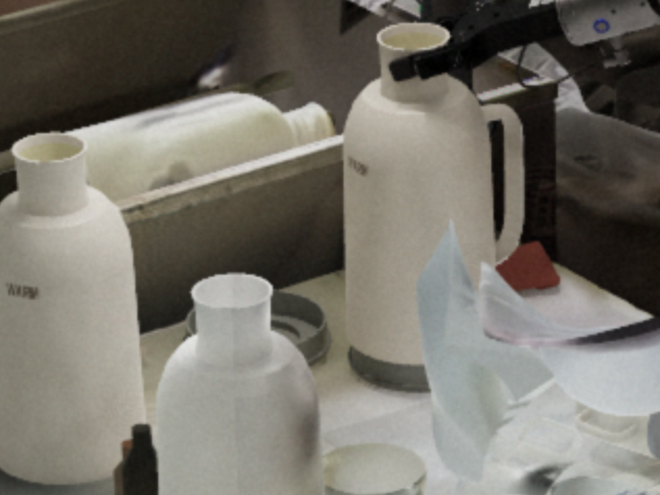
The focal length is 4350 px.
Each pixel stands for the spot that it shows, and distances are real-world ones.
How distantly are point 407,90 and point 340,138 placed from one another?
1.038ft

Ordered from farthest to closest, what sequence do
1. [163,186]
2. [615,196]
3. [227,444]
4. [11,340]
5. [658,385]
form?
[615,196]
[163,186]
[11,340]
[227,444]
[658,385]

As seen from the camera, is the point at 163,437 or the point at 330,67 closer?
the point at 163,437

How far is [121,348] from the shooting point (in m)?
3.602

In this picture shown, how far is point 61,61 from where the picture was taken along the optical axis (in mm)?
4336

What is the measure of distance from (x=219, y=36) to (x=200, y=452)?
119.8 centimetres

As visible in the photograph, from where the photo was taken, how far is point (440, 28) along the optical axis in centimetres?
369.8

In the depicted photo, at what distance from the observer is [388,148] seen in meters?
3.668

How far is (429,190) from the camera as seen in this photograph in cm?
367.5

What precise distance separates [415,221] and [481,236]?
2.72 inches

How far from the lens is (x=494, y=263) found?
3760 mm

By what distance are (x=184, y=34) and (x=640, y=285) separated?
1.741 ft

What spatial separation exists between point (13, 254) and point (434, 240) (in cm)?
37.4

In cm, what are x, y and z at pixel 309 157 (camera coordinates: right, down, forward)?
(-1.9, -8.2, 395.7)

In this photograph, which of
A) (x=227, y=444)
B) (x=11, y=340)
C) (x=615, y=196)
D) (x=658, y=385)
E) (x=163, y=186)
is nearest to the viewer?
(x=658, y=385)

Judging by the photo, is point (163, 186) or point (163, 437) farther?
point (163, 186)

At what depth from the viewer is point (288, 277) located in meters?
3.993

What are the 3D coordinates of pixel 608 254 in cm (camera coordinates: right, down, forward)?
(27.4, 0.7, 429.5)

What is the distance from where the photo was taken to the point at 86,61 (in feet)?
14.281

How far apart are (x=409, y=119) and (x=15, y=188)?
2.597 ft

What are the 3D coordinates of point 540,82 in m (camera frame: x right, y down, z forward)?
(0.197, -0.155, 4.096)

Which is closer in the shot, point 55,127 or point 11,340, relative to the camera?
point 11,340

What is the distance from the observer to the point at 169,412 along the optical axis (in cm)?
330.9
